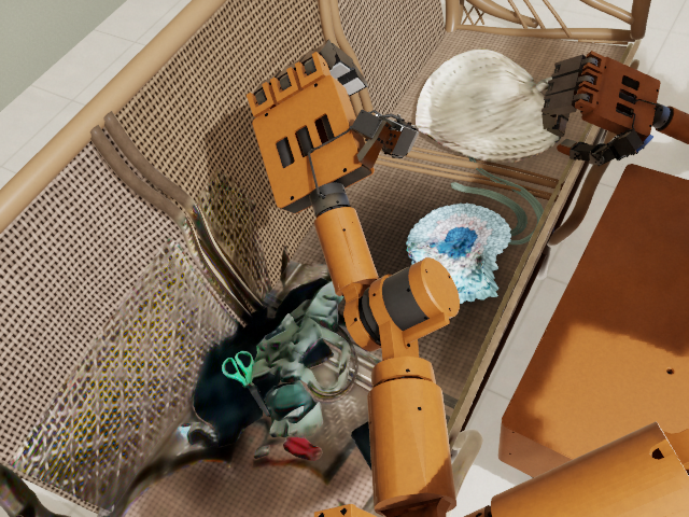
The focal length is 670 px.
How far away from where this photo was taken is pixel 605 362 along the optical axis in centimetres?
104.2

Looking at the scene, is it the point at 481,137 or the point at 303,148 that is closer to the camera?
the point at 303,148

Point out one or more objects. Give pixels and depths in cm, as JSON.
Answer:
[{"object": "long looped fabric scrap", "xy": [331, 338], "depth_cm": 116.6}, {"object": "black cloth", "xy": [225, 405], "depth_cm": 112.3}, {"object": "pale green fabric scrap", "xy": [287, 327], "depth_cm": 117.6}, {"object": "crumpled teal cloth", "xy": [280, 401], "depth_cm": 110.8}]

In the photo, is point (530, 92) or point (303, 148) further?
point (530, 92)

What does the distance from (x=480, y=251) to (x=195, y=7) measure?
2.079ft

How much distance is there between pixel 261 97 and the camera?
82.0 centimetres

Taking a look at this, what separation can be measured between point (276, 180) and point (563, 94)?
0.684 metres

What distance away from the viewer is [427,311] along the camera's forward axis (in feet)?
2.169

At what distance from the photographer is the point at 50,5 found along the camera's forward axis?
218.3 centimetres

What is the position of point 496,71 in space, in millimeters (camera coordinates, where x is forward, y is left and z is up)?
(1494, -338, 414)

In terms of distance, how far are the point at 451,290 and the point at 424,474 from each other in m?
0.199

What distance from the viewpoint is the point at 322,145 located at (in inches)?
30.19

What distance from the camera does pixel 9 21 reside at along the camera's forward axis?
82.01 inches

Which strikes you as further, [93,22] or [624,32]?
[93,22]

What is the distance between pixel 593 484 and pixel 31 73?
2270 mm

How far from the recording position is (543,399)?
3.357 feet

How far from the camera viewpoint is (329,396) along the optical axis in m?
1.107

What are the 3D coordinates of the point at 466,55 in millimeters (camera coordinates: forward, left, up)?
(1515, -275, 456)
